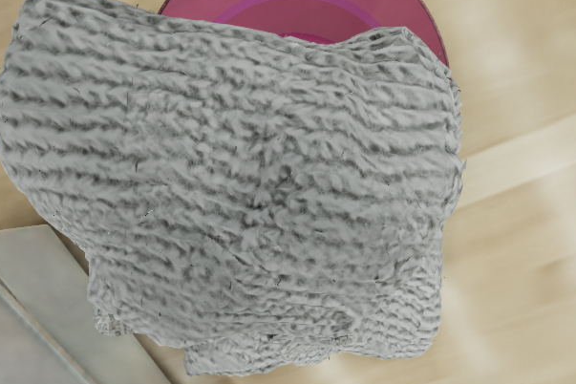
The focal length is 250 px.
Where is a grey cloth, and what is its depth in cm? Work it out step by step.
Position in the image: (334, 163)
Edge pixels: (3, 169), (445, 219)
Size in pixels = √((445 − 3)² + (219 − 169)²) = 445 px
Physical size ≈ 12.7 cm
Distance from the camera = focal length × physical size / size in pixels = 250 × 12.7 / 445 = 7.1 cm
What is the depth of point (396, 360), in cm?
16.2
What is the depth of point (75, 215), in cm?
7.3
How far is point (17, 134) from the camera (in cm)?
6.7
